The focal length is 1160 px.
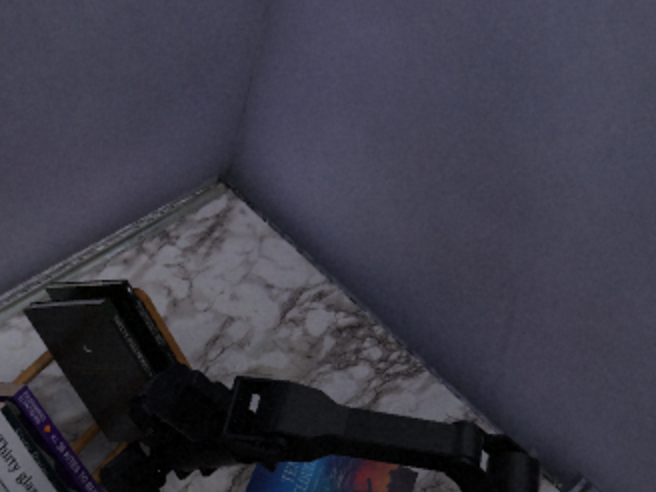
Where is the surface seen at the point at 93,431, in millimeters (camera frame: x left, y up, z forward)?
(301, -238, 1516)

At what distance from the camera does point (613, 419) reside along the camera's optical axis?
1.594m

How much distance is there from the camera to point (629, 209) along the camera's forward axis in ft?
4.602

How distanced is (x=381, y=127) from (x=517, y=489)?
0.629 m

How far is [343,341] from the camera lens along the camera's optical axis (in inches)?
68.97

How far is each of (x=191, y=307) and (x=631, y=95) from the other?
73.5 centimetres

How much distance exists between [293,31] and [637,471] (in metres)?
0.789

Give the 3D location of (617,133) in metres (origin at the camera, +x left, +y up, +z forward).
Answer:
(-0.343, 0.134, 1.360)

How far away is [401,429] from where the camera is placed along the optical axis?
1.165m

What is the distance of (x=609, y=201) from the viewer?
1.419m

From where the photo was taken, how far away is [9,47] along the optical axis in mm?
1323

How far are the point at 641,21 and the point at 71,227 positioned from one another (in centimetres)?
86.3

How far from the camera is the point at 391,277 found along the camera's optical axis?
1785 millimetres

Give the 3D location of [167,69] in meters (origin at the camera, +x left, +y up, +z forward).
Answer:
(0.217, 0.240, 1.587)

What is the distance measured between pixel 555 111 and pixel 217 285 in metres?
0.612

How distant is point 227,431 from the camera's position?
1.165m

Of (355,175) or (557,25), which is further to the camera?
(355,175)

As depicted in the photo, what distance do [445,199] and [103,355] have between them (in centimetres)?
51.8

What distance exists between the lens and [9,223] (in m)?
1.568
